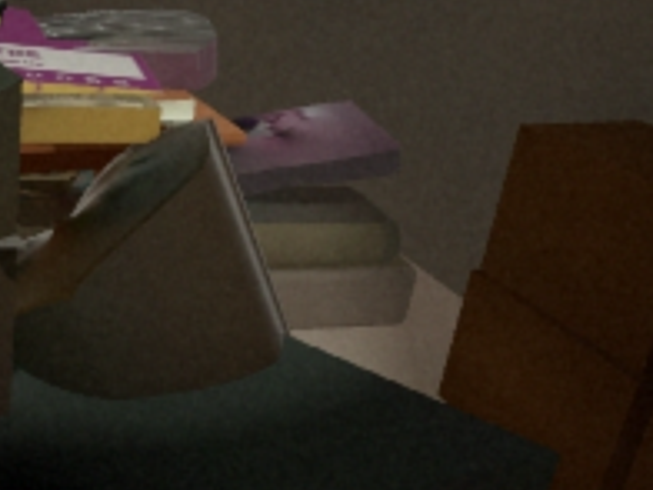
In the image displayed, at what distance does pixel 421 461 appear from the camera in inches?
41.15

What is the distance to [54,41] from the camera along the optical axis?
1.37m

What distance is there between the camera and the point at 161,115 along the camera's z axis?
122.5cm

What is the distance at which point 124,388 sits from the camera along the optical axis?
3.338ft

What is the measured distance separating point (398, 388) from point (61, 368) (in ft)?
1.50

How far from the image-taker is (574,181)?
2061 millimetres

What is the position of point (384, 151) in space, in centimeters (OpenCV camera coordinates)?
(15.1, -27.0, 245.8)

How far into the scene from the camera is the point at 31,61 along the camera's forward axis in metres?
1.24

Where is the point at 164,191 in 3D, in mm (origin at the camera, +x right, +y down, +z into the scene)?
(-203, -66, 1013)

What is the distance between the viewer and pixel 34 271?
3.372 feet

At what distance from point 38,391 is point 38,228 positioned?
127.4 centimetres

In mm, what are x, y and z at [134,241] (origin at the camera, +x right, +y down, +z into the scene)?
(-231, -3, 970)

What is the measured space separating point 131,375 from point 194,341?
9.2 cm

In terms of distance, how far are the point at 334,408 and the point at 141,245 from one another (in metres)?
0.33

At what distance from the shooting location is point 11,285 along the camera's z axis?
2.840ft

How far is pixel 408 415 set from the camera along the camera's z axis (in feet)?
3.69
